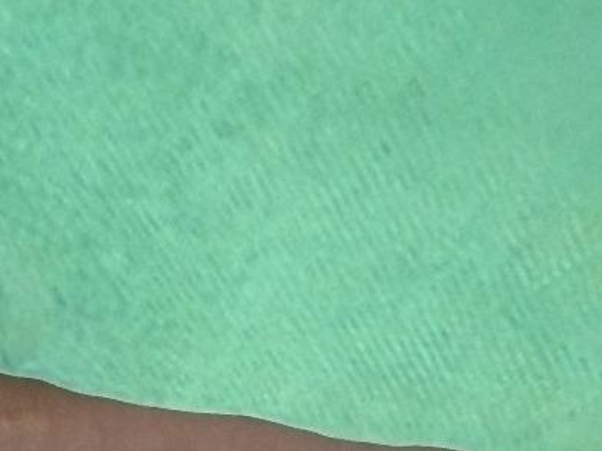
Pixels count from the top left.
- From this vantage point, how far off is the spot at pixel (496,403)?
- In this image, the depth of the spot at pixel (496,403) is roughly 214 mm.
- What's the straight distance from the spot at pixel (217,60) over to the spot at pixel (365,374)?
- The distance separating the spot at pixel (217,60) and the spot at pixel (365,374) is roughly 77 mm.
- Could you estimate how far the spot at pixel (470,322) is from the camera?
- The spot at pixel (470,322) is at a depth of 208 mm.
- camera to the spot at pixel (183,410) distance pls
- The spot at pixel (183,410) is at a depth of 208 mm.
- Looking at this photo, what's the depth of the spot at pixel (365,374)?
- The camera's distance to the spot at pixel (365,374) comes out to 209 mm.
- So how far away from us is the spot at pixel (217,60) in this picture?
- From the lens, the spot at pixel (217,60) is about 188 mm away.
